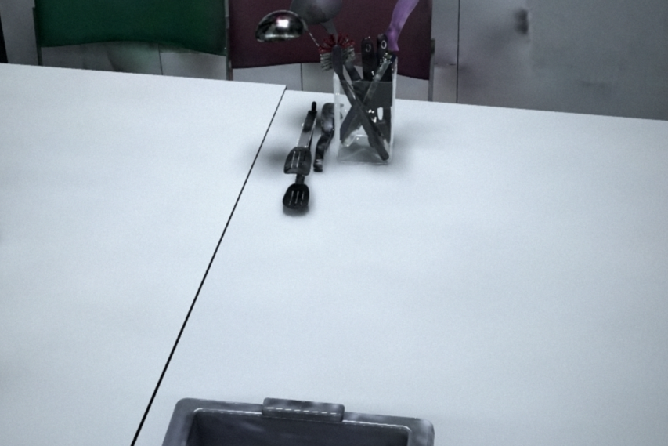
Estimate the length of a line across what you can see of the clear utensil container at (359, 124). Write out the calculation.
Real size ~ 10.2 cm
Edges: (334, 110), (394, 110)
Size in pixels = 394 - 334 = 60 px
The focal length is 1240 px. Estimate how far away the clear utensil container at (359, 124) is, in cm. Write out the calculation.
Distance from the camera = focal length * real size / size in pixels = 1240 * 10.2 / 60 = 210.8 cm
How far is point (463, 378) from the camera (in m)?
1.705
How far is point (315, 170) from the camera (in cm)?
213.9
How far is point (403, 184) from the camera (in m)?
2.107
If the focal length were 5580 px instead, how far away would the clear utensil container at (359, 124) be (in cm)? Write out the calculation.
Distance from the camera = focal length * real size / size in pixels = 5580 * 10.2 / 60 = 948.6 cm
